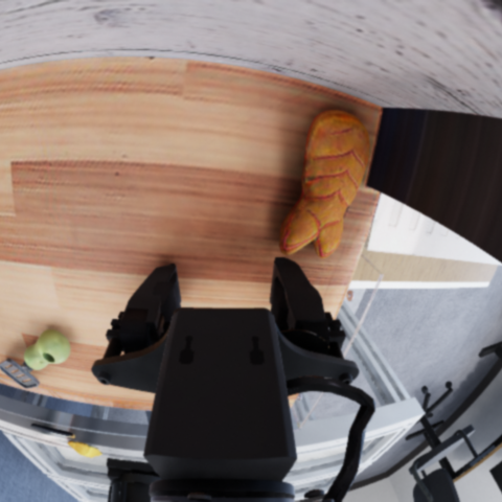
fingers -> the spot at (263,101): lateral, vertical, depth (millimeters)? 17 millimetres to the right / 91 millimetres up / 11 millimetres forward
How much left-right adjustment before the fingers are lined up with the spot at (241,146) (millimeters)? 7 millimetres to the right
lateral/vertical alignment correction for the spot at (351,234)
Report lengths in millimeters. 73 millimetres to the right / 23 millimetres up
Along the approach vector, what's the offset from the TCP to the spot at (351,234) (millimeters)? roughly 14 millimetres
